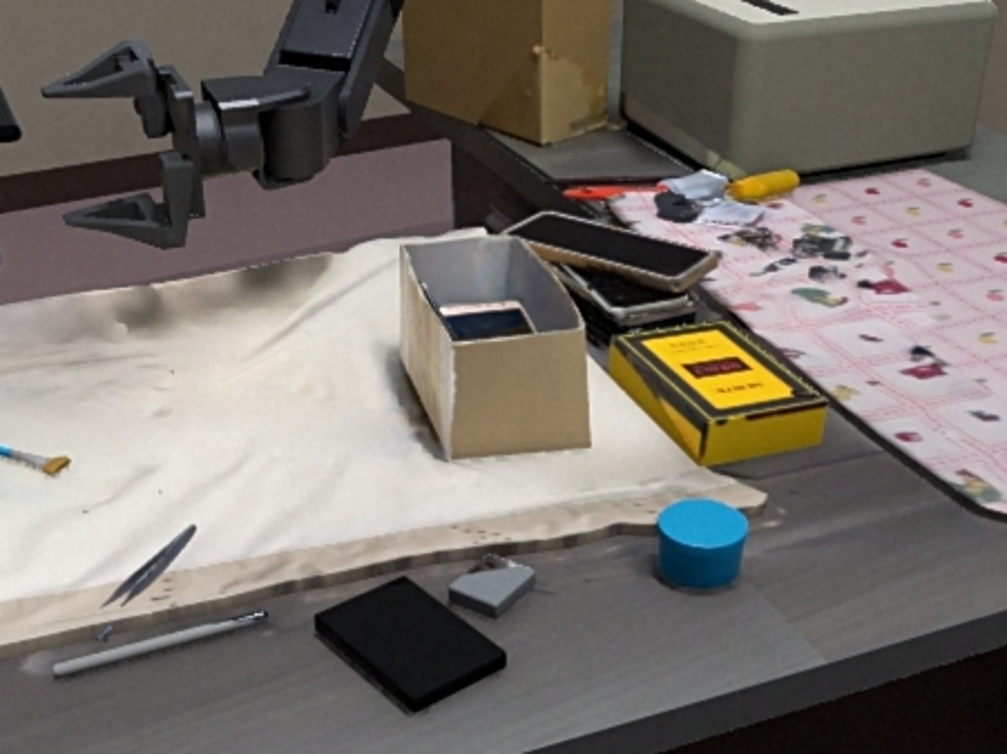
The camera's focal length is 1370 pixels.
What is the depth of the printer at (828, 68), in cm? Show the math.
True span ≈ 40.3 cm
Edge pixels: (621, 85), (988, 55)
Span in pixels = sqrt((988 - 621)^2 + (85 - 55)^2) = 368 px
Depth = focal length * true span / span in pixels = 1370 * 40.3 / 368 = 150.0 cm
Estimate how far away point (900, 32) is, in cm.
142.4
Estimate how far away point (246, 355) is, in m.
1.10
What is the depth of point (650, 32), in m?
1.51
